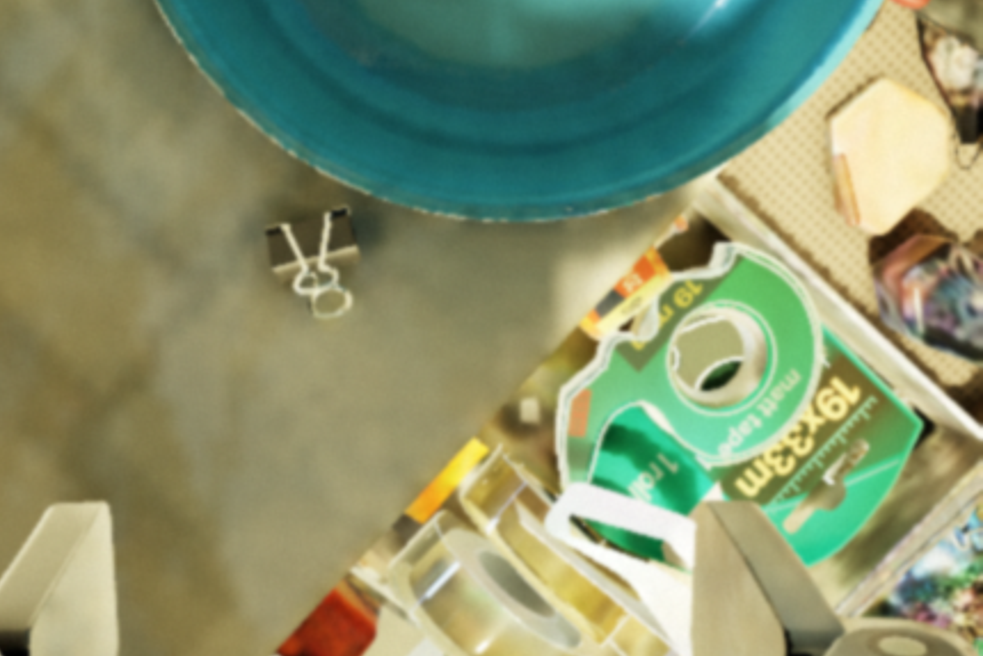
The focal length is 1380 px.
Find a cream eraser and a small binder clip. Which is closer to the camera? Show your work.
Cream eraser: pixel (906, 133), depth ≈ 42.6 cm
Small binder clip: pixel (307, 241), depth ≈ 23.9 cm
Depths: 23.9 < 42.6
Closer to the camera: small binder clip
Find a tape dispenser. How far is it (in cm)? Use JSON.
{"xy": [547, 558], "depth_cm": 39.4}
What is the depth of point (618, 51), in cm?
23.2
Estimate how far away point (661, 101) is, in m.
0.225
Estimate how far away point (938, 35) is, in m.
0.422
